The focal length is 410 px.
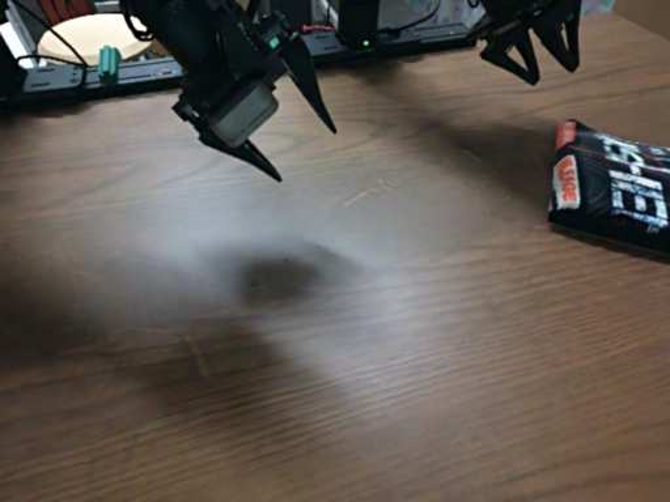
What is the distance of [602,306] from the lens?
1.181 feet

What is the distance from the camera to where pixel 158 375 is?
12.29 inches

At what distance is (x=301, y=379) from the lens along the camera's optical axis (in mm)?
312

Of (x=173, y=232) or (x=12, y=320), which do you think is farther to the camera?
(x=173, y=232)

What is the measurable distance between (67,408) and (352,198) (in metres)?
0.312

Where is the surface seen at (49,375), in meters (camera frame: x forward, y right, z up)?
(0.311, -0.218, -0.095)

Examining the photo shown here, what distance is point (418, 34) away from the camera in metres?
0.648

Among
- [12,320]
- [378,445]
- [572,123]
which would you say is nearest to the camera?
[378,445]

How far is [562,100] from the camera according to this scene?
0.584 m

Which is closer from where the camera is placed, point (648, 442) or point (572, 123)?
point (648, 442)

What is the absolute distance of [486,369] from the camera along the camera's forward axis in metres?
0.320

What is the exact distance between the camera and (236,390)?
30.6cm

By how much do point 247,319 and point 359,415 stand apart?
0.120 metres

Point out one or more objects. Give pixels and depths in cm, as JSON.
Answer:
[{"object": "folded black shirt", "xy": [601, 198], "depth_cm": 39.9}]

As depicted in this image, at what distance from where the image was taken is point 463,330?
34.2 cm

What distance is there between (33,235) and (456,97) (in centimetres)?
54.5

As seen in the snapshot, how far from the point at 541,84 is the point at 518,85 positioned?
0.036 meters

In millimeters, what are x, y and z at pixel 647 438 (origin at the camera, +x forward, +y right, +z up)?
(289, 222, -133)
